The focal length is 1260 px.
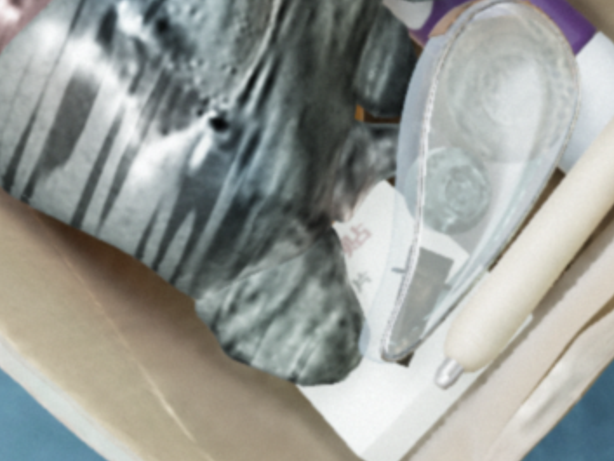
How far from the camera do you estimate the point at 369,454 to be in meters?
0.292

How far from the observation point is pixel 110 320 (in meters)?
0.247

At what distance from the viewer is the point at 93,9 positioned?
243mm

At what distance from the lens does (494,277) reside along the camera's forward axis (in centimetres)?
27.9

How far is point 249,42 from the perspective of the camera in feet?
0.789

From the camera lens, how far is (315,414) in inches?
12.57

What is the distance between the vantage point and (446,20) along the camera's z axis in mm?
286

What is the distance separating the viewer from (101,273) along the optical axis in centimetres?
27.6

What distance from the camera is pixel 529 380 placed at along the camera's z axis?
0.195m

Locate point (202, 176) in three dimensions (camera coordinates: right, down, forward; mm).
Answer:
(-21, -11, 252)

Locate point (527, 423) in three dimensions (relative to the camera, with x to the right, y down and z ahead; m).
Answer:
(0.033, 0.029, 0.187)
